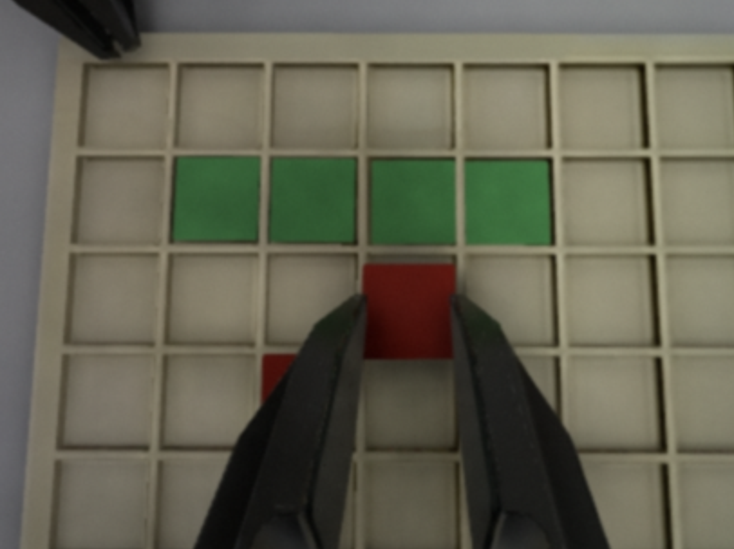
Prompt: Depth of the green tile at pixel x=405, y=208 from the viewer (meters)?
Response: 0.106 meters

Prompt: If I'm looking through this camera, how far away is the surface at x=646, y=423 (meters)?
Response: 0.104 meters

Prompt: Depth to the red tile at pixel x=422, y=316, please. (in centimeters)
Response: 9.9 centimeters

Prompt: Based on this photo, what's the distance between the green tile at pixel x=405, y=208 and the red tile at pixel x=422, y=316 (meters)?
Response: 0.031 meters

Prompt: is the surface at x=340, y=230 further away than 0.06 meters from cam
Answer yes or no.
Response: yes

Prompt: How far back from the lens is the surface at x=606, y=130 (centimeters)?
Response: 9.8 centimeters

